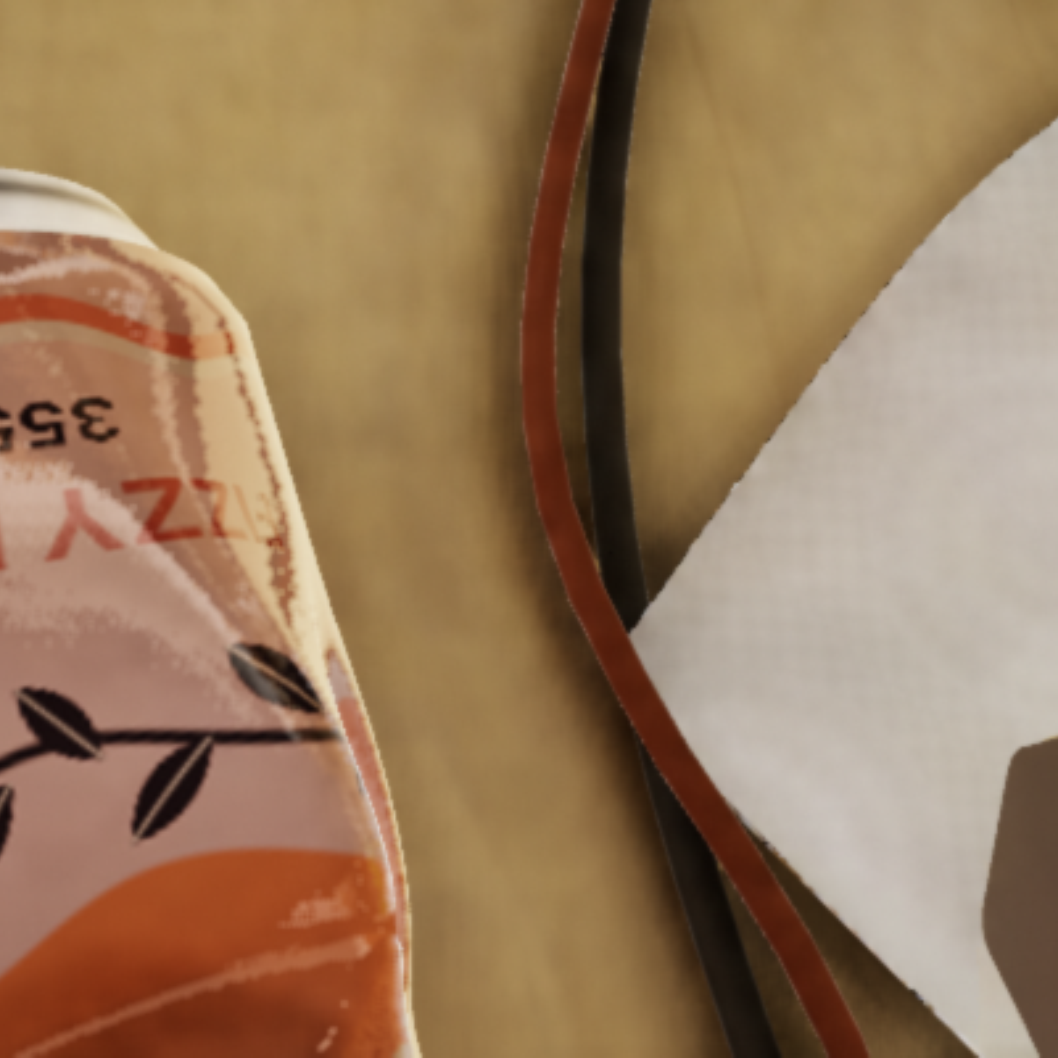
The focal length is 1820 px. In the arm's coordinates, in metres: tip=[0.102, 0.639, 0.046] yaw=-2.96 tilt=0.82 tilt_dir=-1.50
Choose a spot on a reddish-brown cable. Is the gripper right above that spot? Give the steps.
Reddish-brown cable: pixel (579, 558)
Spot straight below the gripper: (229, 883)
Error right in the picture: about 0.037 m
Error up in the picture: about 0.035 m
Picture right, in the arm's axes = (cos(yaw), sin(yaw)) = (cos(-2.96), sin(-2.96)) = (-0.984, -0.181)
Picture up, in the arm's axes = (-sin(yaw), cos(yaw)) = (0.181, -0.984)
Move = error right * picture right + error up * picture up = 0.037 * (-0.984, -0.181) + 0.035 * (0.181, -0.984) = (-0.030, -0.041) m
Target = tip + move = (0.102, 0.639) + (-0.030, -0.041) = (0.072, 0.598) m
Distance to move = sqrt((-0.030)^2 + (-0.041)^2) = 0.051 m
Lined up (within 0.02 m)? 0.051 >= 0.02, so no
